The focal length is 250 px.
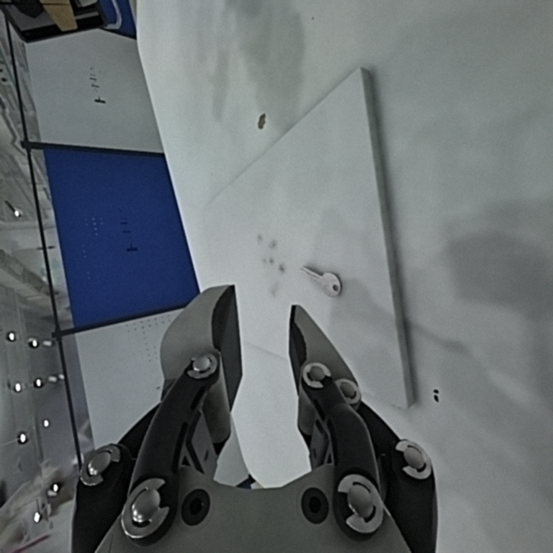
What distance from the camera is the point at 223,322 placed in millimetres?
88

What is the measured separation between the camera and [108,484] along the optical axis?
0.209ft

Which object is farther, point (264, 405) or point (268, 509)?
point (264, 405)

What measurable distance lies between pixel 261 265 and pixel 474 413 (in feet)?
0.655

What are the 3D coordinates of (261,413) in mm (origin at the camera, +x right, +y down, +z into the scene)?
(-21, 196, 359)

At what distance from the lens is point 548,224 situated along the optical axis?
0.312 ft

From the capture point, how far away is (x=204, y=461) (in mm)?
78

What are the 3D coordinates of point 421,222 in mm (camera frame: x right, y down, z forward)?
(77, -29, 133)

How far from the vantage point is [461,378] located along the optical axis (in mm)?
130

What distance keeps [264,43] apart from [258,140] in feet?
0.240

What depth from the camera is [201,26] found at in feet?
1.016

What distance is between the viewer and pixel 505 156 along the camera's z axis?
0.102 meters

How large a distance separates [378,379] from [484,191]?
0.396ft

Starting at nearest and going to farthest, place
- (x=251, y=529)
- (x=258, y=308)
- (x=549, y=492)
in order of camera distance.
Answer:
(x=251, y=529) → (x=549, y=492) → (x=258, y=308)

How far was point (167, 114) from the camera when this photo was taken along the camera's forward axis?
500 mm

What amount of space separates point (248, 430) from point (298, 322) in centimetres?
39.5

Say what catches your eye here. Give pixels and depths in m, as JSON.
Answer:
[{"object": "silver key", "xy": [325, 284], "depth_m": 0.185}]

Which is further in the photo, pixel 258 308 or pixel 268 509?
pixel 258 308
